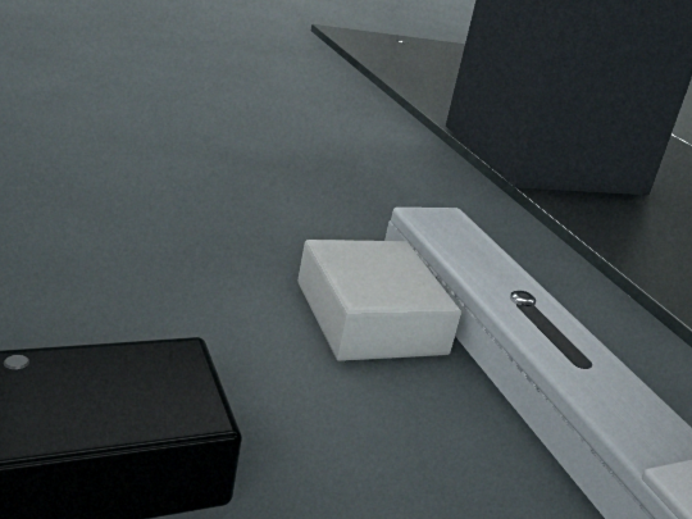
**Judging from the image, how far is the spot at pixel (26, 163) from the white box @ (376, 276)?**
258 millimeters

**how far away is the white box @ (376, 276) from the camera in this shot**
421 millimeters

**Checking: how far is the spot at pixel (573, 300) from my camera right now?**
504 millimeters

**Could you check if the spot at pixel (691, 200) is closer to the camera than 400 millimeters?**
no

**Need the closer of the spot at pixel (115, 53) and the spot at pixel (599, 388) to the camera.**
the spot at pixel (599, 388)

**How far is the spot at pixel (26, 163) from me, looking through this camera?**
540 millimeters

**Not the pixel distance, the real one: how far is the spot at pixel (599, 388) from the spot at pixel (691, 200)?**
419 millimeters

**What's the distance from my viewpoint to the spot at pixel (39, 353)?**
315 millimeters

